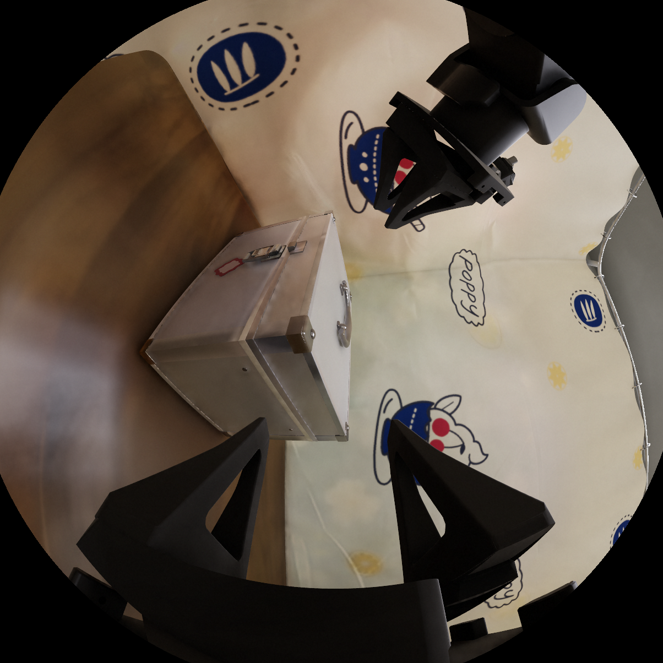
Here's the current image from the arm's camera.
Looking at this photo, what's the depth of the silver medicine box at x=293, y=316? In this image, the depth of the silver medicine box at x=293, y=316 is roughly 5.8 in.
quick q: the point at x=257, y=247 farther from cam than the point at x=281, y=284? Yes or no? Yes.
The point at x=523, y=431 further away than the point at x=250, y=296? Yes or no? Yes.
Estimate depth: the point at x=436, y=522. From the lens, the point at x=436, y=522 is about 12.1 in away.
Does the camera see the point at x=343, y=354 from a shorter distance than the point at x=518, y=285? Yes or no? Yes.
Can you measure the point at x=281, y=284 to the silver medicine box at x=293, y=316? A straight line from the point at x=281, y=284 to the silver medicine box at x=293, y=316 would be 1.9 in long.
